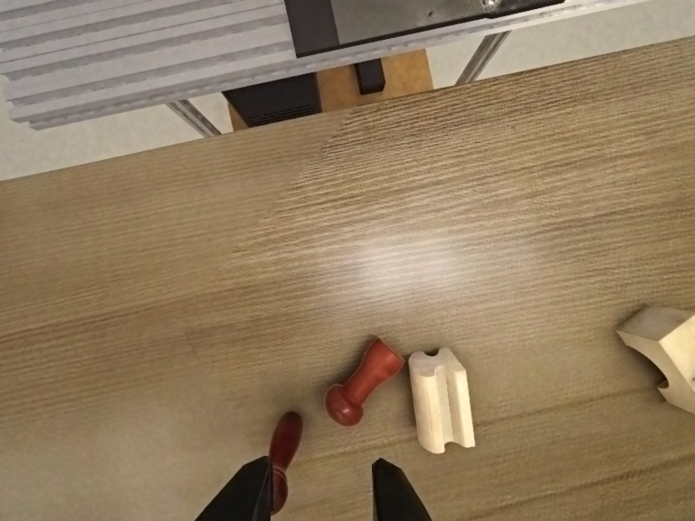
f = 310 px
Of pixel column 376, row 497 and pixel column 672, row 251, the lower depth value goes to pixel column 376, row 497.
The camera sees the grooved wooden block at column 447, row 419 at a depth of 19.1cm.
The depth of pixel column 404, row 87 is 75.7cm.
Pixel column 248, row 245 is at a depth of 21.4cm.
From the viewpoint of this photo, pixel column 502, row 275 is 21.5cm away.
The image puts pixel column 9, row 273 at a depth of 21.3cm.
The vector from pixel column 7, row 511 to the grooved wooden block at column 447, row 419 has a length of 30.7cm.
